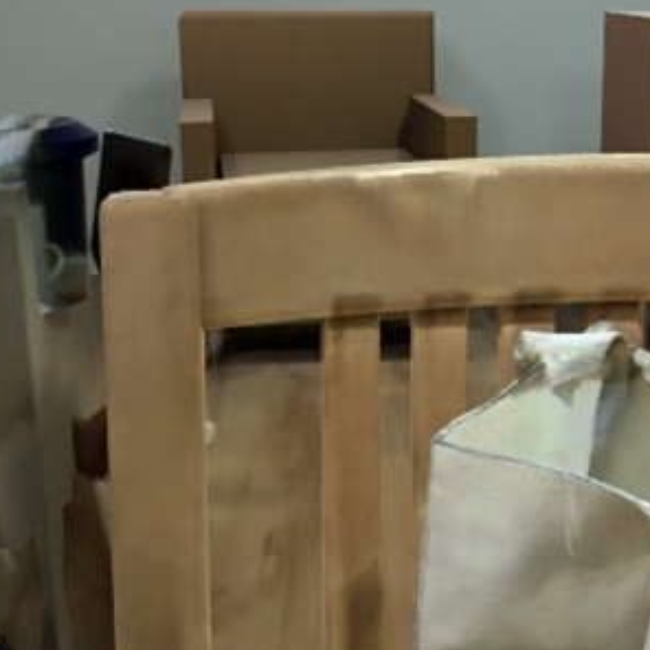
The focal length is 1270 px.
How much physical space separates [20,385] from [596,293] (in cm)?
100.6

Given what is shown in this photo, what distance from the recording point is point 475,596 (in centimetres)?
44.3

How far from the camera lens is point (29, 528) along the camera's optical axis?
155.8 cm

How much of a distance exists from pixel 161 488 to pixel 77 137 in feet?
3.186

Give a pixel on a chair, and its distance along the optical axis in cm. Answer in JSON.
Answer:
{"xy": [187, 238], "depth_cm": 60.3}

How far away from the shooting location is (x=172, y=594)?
625 mm

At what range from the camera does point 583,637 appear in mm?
422

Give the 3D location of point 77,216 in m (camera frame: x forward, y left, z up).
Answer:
(1.565, 0.294, 0.131)

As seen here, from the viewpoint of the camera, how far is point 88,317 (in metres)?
1.776

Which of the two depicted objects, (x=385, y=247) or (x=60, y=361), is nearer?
(x=385, y=247)

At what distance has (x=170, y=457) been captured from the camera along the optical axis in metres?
0.616

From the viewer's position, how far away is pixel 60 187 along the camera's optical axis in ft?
5.006

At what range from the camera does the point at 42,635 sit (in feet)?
5.234

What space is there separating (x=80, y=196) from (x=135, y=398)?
0.995 metres

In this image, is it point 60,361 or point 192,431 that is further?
point 60,361

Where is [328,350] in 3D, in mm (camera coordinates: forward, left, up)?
(639, -2, -13)

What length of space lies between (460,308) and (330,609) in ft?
0.543
